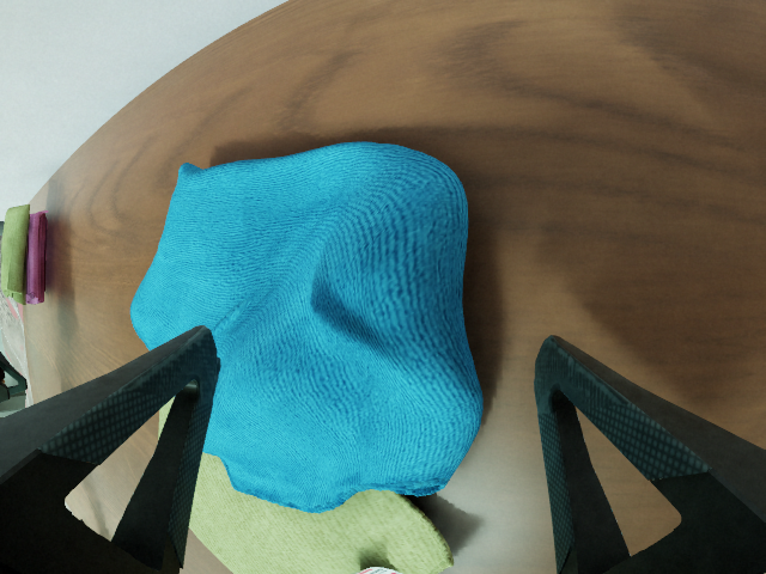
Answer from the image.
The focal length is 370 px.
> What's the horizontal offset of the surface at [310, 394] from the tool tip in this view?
For the surface at [310, 394]: 0.023 meters left.
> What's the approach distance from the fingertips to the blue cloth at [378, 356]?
0.011 meters along the approach axis.
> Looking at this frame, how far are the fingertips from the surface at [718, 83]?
Something like 0.164 meters.
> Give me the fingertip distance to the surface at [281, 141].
That's about 0.137 meters.
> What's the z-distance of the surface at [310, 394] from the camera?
Somewhere near 0.119 meters.
